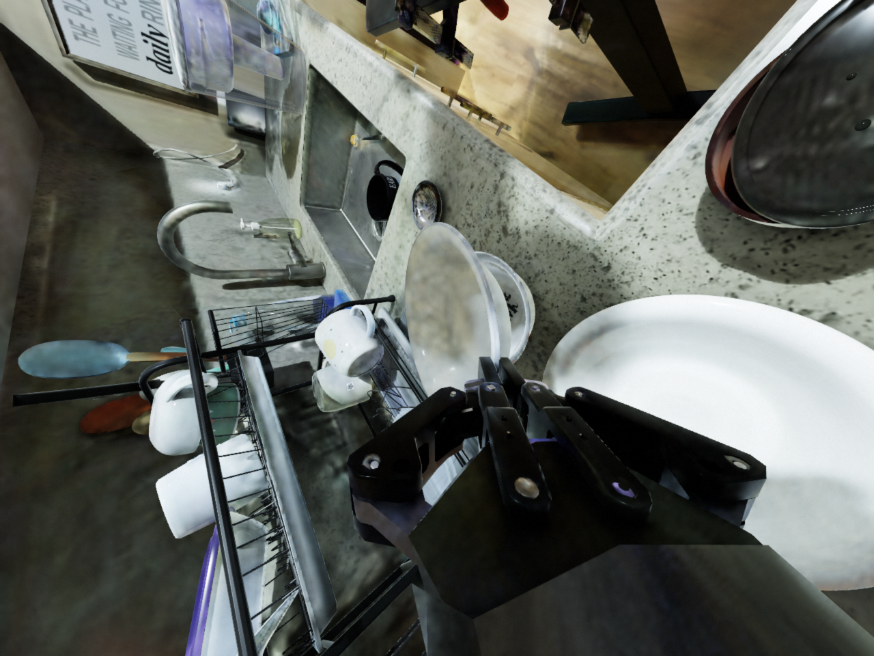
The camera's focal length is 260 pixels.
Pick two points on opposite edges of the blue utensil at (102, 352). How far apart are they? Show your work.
Real size ≈ 5.5 cm
Endpoints: (102, 341), (102, 374)
Size in pixels = 374 - 341 = 33 px
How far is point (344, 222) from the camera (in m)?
0.97
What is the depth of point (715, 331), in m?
0.19
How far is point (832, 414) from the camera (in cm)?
16.5
